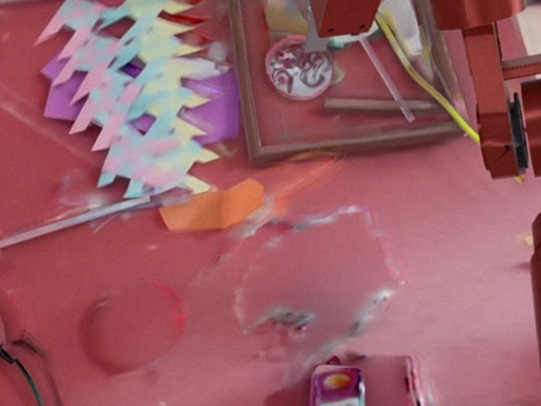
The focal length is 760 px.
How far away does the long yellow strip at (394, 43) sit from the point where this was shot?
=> 0.834 meters
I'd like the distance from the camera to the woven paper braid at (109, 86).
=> 0.791 meters
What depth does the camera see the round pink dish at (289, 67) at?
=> 0.821 meters
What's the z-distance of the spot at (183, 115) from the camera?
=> 0.796 meters
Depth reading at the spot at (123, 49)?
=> 0.808 meters
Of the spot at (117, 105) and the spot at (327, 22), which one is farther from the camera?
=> The spot at (117, 105)
